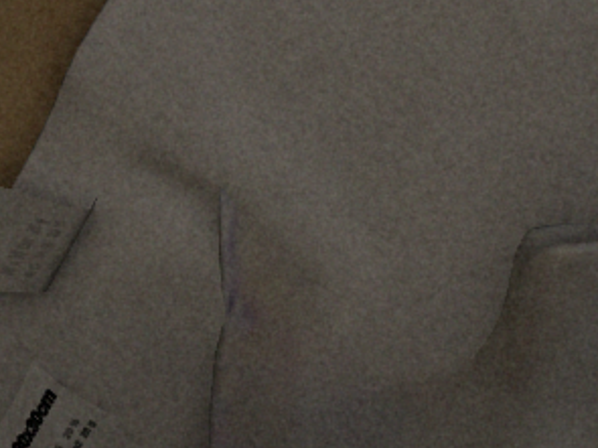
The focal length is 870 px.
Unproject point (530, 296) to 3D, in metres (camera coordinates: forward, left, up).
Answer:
(0.262, -0.071, -0.023)

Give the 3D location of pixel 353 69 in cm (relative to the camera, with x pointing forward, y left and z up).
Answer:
(26.0, -1.7, 4.6)

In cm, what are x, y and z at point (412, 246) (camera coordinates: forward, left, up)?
(27.4, -3.6, -0.7)

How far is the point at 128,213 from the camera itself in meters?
0.283

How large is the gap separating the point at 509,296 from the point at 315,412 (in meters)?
0.074

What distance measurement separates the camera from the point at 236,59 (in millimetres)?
263

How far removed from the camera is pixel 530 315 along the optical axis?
264 mm

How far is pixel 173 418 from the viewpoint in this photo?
1.007 ft

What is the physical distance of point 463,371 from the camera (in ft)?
0.924

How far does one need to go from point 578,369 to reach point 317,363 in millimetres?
84

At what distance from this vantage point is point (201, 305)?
291 millimetres

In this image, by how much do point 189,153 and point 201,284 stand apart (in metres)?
0.044

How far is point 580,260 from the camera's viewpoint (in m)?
0.253

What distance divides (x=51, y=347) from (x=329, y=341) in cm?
9.2

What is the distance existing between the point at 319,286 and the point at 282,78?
0.222 feet

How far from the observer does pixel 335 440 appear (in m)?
0.291

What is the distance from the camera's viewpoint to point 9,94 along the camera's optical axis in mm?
282
